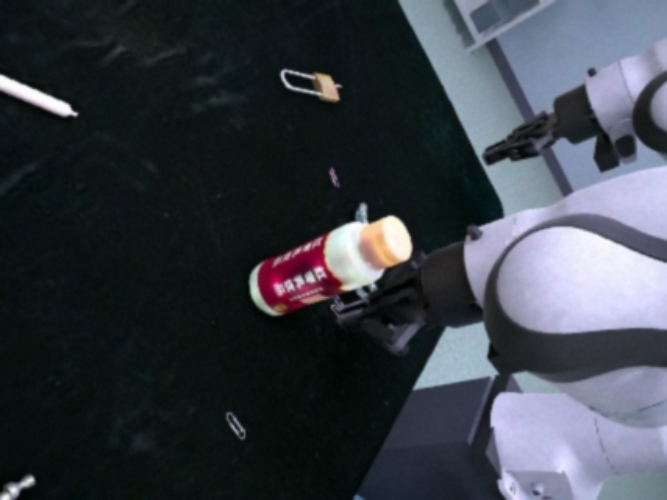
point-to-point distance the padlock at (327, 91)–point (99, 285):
42.9 cm
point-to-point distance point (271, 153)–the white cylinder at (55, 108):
24.5 cm
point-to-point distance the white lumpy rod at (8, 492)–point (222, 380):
18.5 cm
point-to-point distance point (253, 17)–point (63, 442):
53.5 cm
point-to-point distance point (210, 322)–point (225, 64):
30.4 cm
